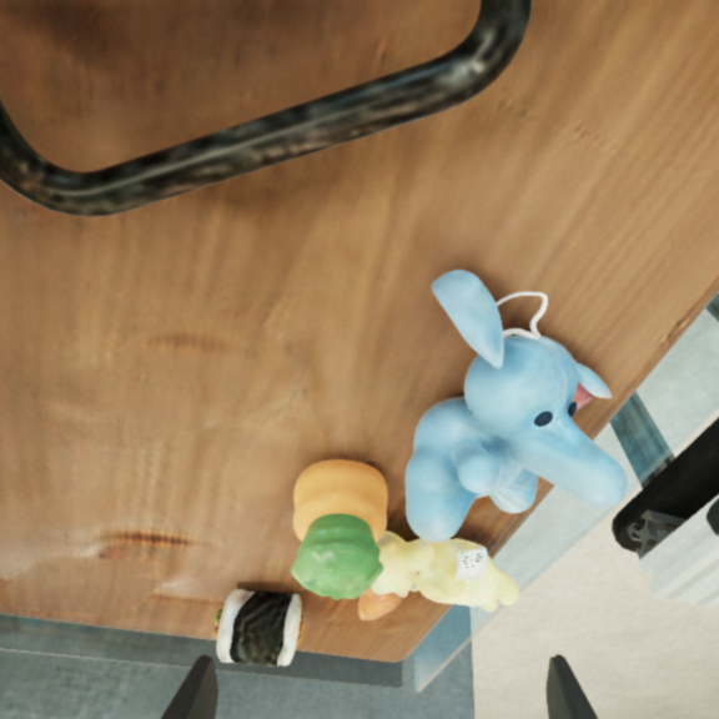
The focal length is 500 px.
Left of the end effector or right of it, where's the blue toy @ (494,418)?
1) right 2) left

1)

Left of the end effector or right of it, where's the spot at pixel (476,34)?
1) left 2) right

2)

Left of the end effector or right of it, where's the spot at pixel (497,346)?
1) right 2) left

1)

